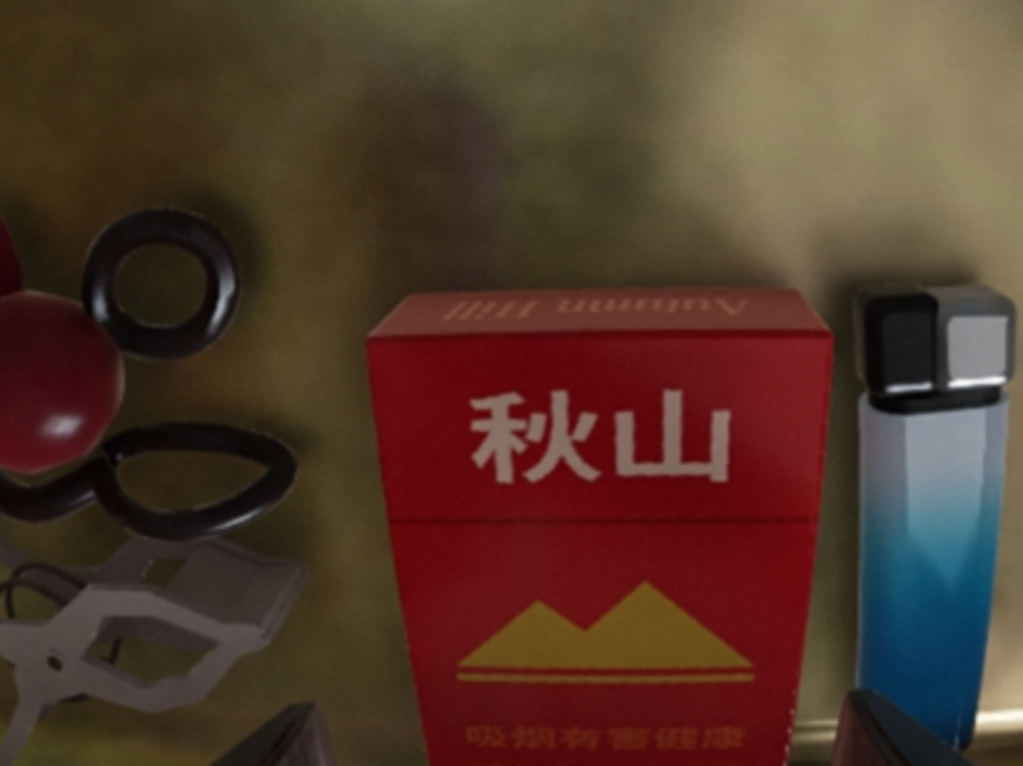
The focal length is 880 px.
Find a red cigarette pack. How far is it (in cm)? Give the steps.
Pixel: (674, 607)
Edges: (394, 568), (812, 568)
Apparent size = 812 − 394 = 418 px
Actual size ≈ 5.4 cm
Distance from the camera = focal length × actual size ÷ apparent size = 880 × 5.4 ÷ 418 = 11.4 cm
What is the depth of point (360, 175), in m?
0.11
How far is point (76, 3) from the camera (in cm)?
10.3
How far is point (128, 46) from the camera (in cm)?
10.6
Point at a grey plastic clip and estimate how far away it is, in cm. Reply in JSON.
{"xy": [208, 590], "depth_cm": 12.8}
